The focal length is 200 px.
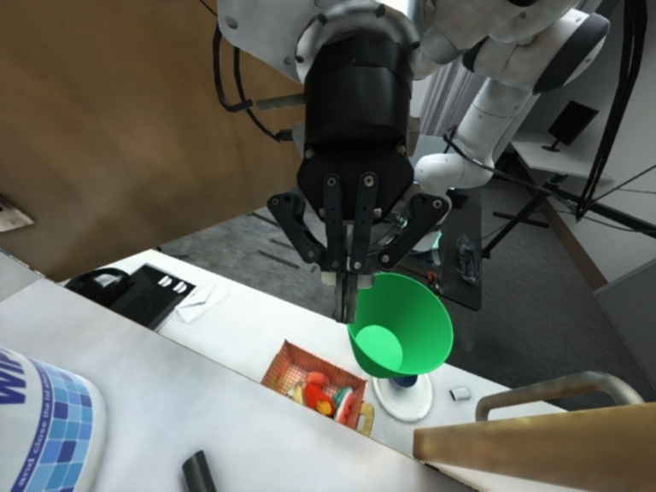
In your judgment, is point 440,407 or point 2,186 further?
point 440,407

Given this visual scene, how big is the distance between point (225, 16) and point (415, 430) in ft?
1.054

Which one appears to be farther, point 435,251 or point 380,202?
point 435,251

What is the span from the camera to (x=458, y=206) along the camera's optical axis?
3.939 ft

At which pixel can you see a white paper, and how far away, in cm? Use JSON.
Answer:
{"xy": [201, 302], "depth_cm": 76.7}

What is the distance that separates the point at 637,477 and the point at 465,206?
1461 millimetres

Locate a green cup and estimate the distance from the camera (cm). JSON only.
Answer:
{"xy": [404, 320], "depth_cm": 20.1}

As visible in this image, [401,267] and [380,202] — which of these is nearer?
[380,202]

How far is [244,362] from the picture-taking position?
2.100ft

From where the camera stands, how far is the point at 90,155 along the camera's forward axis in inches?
8.35

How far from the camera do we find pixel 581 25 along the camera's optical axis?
12.71 inches

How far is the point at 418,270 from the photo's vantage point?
2.833 feet

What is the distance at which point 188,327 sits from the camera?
0.705m

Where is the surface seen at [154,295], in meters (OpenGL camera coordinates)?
(-0.666, -0.191, -0.773)

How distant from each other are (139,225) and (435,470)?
0.410m

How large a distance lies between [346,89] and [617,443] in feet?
0.554

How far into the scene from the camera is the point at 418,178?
0.678m

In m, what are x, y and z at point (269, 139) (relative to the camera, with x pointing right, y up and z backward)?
(-0.093, 0.170, -0.322)

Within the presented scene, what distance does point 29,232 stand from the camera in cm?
21.6
